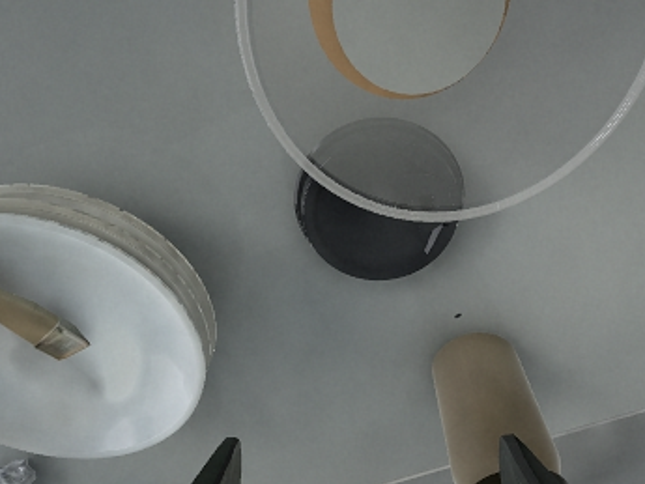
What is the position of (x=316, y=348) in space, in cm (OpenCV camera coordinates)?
(-0.3, 7.1, 32.9)

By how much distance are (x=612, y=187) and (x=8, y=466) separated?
453 millimetres

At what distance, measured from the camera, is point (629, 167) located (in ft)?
0.858

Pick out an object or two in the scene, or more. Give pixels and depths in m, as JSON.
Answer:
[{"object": "brown container", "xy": [477, 415], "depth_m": 0.260}]

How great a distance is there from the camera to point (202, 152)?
0.268 m

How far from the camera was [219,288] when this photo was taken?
30.9 centimetres

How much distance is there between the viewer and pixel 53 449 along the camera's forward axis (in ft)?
0.965

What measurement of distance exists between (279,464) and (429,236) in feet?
0.751

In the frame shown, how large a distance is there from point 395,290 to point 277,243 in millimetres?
76

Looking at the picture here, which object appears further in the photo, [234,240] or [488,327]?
[488,327]

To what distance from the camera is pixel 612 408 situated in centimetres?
34.6

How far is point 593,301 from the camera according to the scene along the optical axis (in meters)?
0.303

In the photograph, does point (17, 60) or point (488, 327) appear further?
point (488, 327)

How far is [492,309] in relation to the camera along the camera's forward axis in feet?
1.012

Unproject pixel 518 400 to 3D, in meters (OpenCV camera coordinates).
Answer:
(0.106, 0.087, 0.265)

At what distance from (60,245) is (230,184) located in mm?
86

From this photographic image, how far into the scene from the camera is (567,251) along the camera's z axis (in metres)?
0.287
